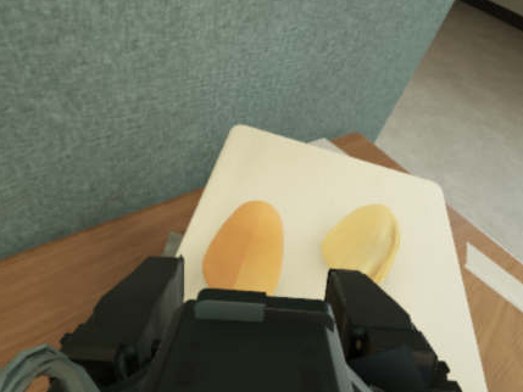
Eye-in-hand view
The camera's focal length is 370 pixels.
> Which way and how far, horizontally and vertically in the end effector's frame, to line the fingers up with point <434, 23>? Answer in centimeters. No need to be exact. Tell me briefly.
You'd move 21 cm right and 12 cm up.
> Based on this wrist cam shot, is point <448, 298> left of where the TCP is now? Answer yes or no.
No
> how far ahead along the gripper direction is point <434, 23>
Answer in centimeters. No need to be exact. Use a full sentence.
The approach-axis offset between the TCP and point <434, 23> is 36 cm.
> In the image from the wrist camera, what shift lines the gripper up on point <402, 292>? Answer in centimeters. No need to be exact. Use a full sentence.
To center point <402, 292> on the tool axis, the gripper moves 7 cm right and 3 cm down.
